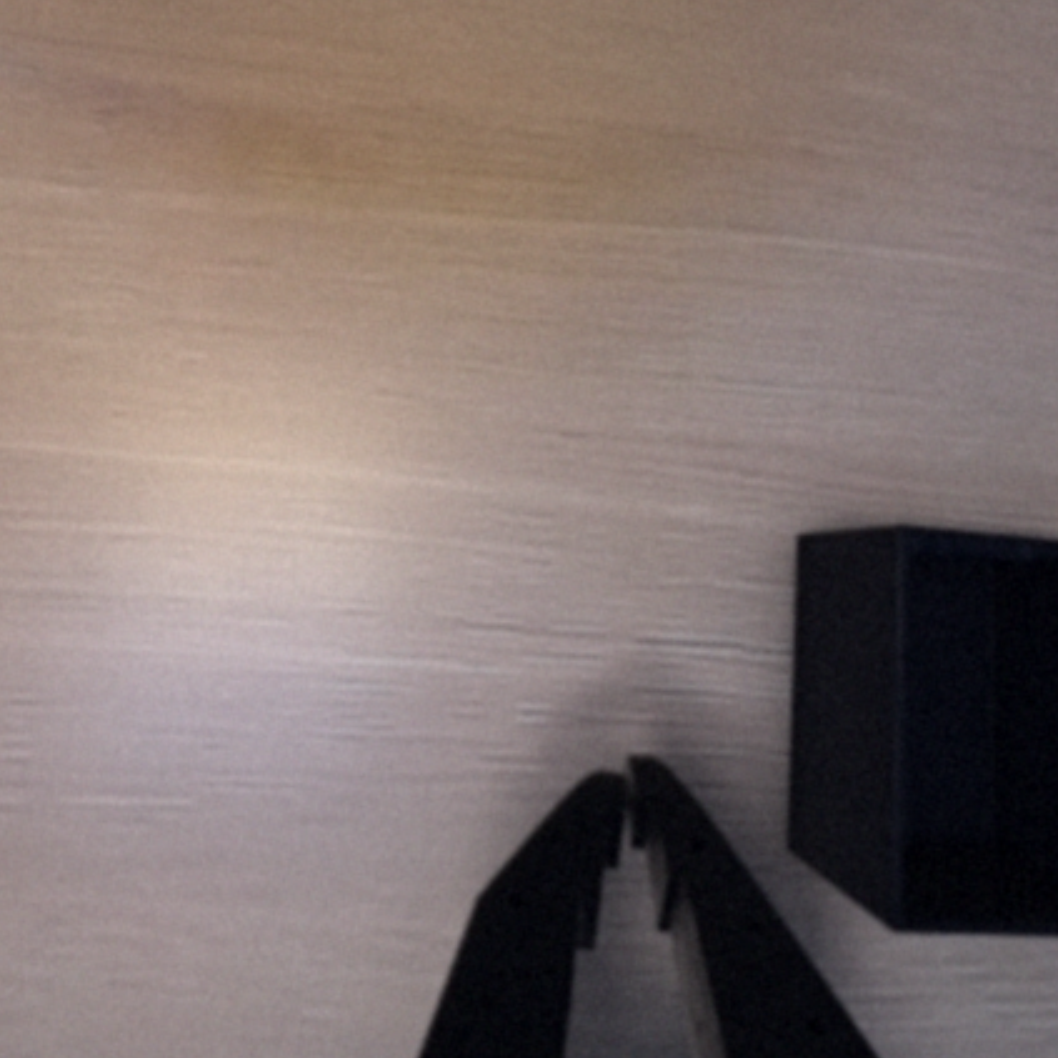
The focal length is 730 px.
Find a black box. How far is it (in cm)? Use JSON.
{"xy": [1014, 674], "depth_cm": 16.1}
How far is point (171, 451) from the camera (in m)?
0.153
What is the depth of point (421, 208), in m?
0.165
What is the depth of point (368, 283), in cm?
16.2
